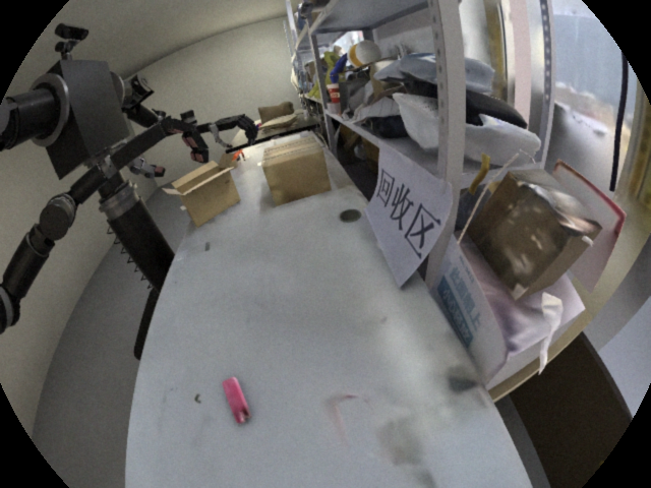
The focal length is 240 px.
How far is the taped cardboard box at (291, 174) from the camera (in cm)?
72.0
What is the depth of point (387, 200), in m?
0.557
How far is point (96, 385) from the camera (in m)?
1.024
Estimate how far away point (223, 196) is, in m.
0.788
